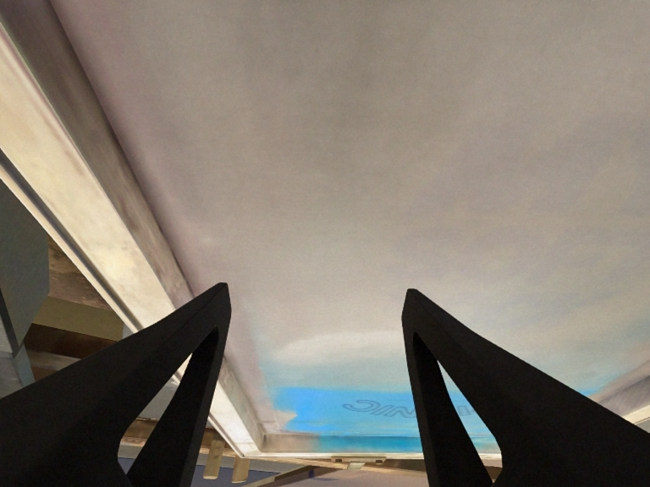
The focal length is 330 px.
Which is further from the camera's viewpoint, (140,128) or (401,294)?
(401,294)

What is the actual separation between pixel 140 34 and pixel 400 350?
0.273 m

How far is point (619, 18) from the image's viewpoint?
0.107 m

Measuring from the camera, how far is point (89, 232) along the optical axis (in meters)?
0.153

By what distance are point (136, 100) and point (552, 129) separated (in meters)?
0.166

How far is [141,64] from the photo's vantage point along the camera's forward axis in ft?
0.392

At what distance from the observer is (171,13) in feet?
0.354

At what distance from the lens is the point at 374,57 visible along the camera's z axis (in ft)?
0.384

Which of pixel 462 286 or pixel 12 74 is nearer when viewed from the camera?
pixel 12 74

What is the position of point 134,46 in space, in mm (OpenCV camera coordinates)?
(-66, -68, 115)

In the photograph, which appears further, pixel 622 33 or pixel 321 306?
pixel 321 306

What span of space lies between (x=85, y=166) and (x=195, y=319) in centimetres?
8.6

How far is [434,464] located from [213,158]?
5.41 inches

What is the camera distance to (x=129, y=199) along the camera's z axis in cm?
15.2

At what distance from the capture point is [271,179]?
156 mm

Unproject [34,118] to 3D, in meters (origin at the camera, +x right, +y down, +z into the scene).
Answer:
(-0.098, -0.042, 0.112)

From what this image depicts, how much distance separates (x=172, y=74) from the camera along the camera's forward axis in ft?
0.400
